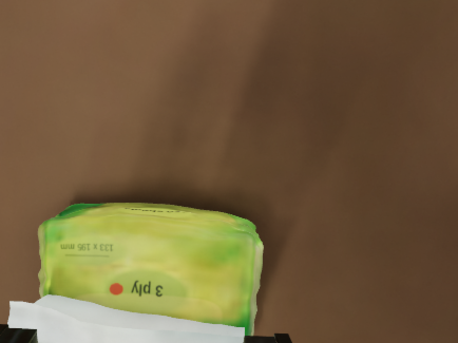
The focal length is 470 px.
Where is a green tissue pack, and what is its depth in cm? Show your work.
Position in the image: (137, 242)
Edge pixels: (38, 237), (259, 278)
Size in the image = √((259 - 38)² + (278 - 237)²) = 225 px
Actual size ≈ 13.6 cm
Depth = focal length · actual size / size in the image = 470 · 13.6 / 225 = 28.4 cm
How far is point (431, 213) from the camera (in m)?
0.322
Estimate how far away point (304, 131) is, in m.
0.315
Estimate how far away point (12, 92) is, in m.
0.319
